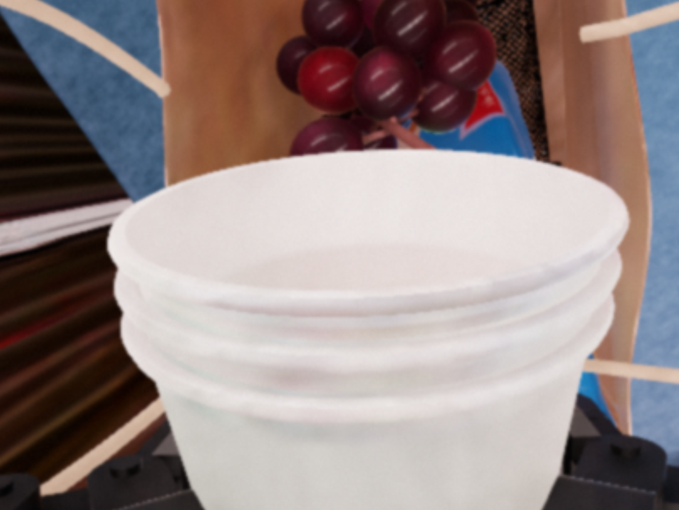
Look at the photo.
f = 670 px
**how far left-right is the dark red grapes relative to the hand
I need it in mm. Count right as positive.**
-2

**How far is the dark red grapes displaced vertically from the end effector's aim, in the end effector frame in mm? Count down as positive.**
-83

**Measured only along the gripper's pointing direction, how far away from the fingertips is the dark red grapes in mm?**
49

